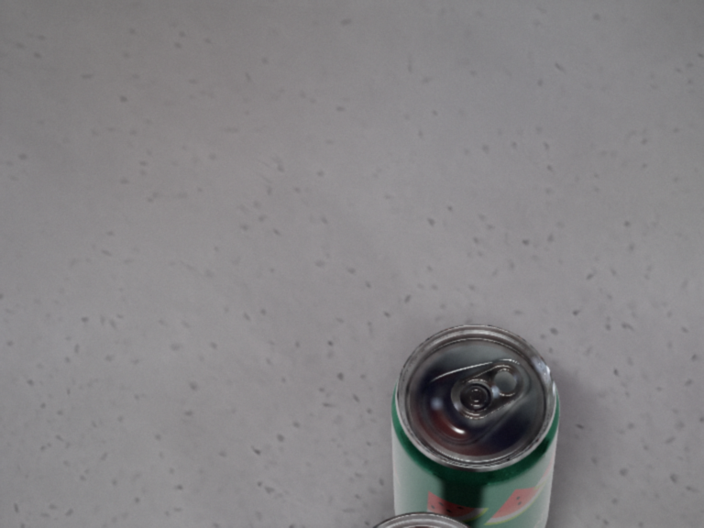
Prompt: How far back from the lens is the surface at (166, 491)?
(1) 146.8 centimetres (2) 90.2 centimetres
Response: (2) 90.2 centimetres

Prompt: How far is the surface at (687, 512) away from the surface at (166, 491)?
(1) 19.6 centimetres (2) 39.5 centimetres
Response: (1) 19.6 centimetres

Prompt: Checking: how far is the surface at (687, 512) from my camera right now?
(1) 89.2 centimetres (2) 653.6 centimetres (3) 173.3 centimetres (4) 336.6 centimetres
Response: (1) 89.2 centimetres

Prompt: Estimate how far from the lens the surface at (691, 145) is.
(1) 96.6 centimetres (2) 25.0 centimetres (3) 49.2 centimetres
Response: (1) 96.6 centimetres

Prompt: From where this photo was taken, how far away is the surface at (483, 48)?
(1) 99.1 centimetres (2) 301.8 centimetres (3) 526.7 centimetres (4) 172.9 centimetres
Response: (1) 99.1 centimetres

